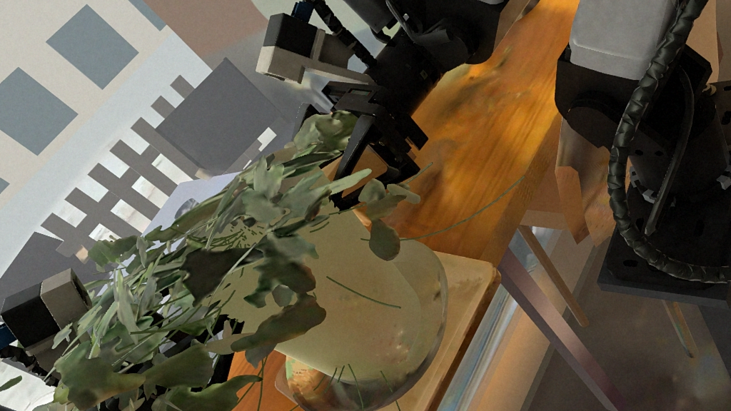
The trailing green plant near [370, 311] is at a depth of 40.0 cm.
The z-distance from the camera to the surface at [345, 360] is 41.3 cm.
The surface at [181, 229] and the surface at [199, 289] differ in depth, and the closer of them is the surface at [199, 289].
The distance from the camera to the surface at [205, 200] is 43.3 cm.
Of the surface at [407, 132] and the surface at [123, 311], the one in front from the camera's view is the surface at [123, 311].
Relative to the camera, the surface at [634, 238] sits at a depth of 30.6 cm.
